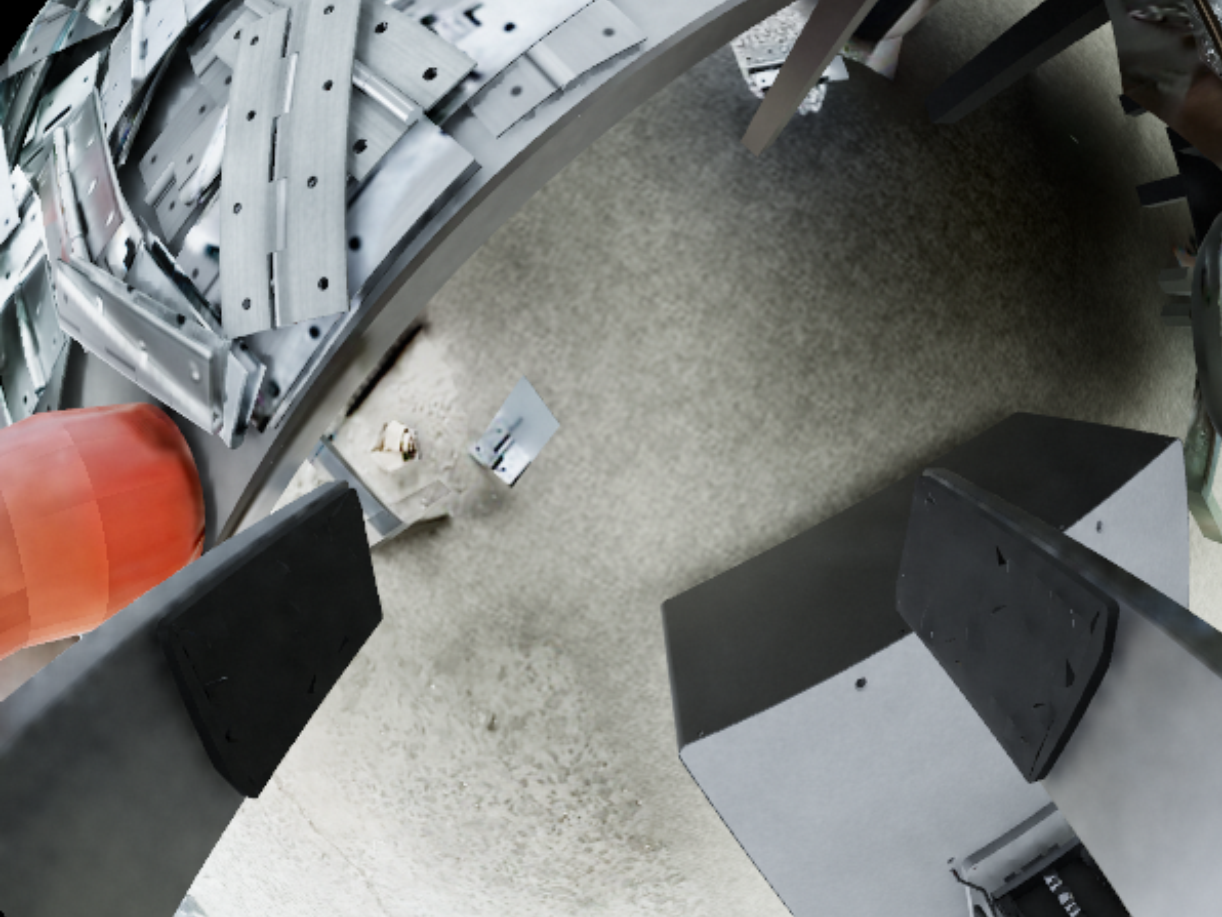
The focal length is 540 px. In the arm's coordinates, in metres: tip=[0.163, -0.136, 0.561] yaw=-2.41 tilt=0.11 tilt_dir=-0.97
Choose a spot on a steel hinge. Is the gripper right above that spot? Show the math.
Steel hinge: at (91, 310)
Where the gripper would land: (632, 399)
Error right in the picture ≈ -0.222 m
Error up in the picture ≈ 0.076 m
Picture right, in the arm's axes = (cos(yaw), sin(yaw)) = (cos(-2.41), sin(-2.41)) = (-0.744, -0.668)
Picture up, in the arm's axes = (-sin(yaw), cos(yaw)) = (0.668, -0.744)
Move = error right × picture right + error up × picture up = -0.222 × (-0.744, -0.668) + 0.076 × (0.668, -0.744) = (0.216, 0.092) m
Target = tip + move = (0.163, -0.136) + (0.216, 0.092) = (0.379, -0.044) m
Distance to move = √(0.216² + 0.092²) = 0.235 m
Lined up (within 0.02 m)? 0.235 ≥ 0.02, so no
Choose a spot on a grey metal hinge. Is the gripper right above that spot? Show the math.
Grey metal hinge: at (312, 120)
Where the gripper would land: (632, 399)
Error right in the picture ≈ -0.106 m
Error up in the picture ≈ 0.122 m
Picture right, in the arm's axes = (cos(yaw), sin(yaw)) = (cos(-2.41), sin(-2.41)) = (-0.744, -0.668)
Picture up, in the arm's axes = (-sin(yaw), cos(yaw)) = (0.668, -0.744)
Move = error right × picture right + error up × picture up = -0.106 × (-0.744, -0.668) + 0.122 × (0.668, -0.744) = (0.160, -0.020) m
Target = tip + move = (0.163, -0.136) + (0.160, -0.020) = (0.323, -0.156) m
Distance to move = √(0.160² + (-0.020)²) = 0.161 m
Lined up (within 0.02 m)? 0.161 ≥ 0.02, so no
